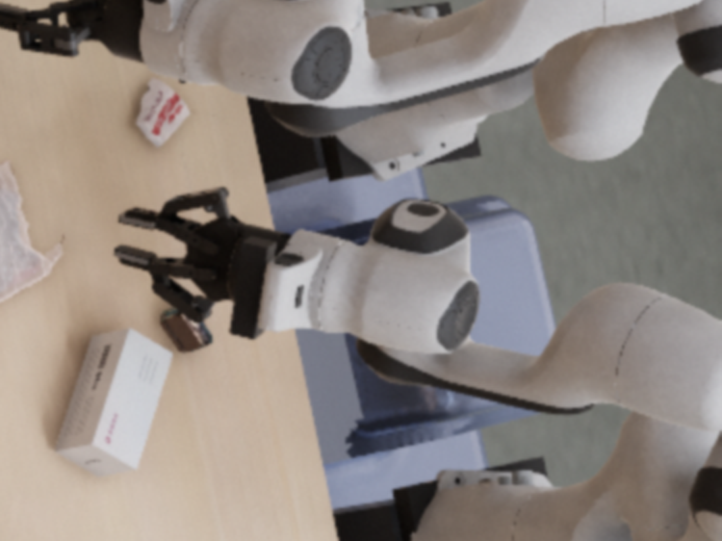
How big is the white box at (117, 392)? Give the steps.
Actual span ~ 14.5 cm
Opposite edges: (91, 471), (137, 333)
Apparent span = sqrt((137 - 91)**2 + (471 - 333)**2) = 145 px
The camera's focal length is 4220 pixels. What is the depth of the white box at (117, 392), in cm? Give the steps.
Distance from the camera = focal length * actual span / apparent span = 4220 * 14.5 / 145 = 422.0 cm
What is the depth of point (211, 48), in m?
3.76
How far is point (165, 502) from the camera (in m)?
4.24
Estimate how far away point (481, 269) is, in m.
4.51
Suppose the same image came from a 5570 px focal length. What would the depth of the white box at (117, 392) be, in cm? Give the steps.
Distance from the camera = focal length * actual span / apparent span = 5570 * 14.5 / 145 = 557.0 cm
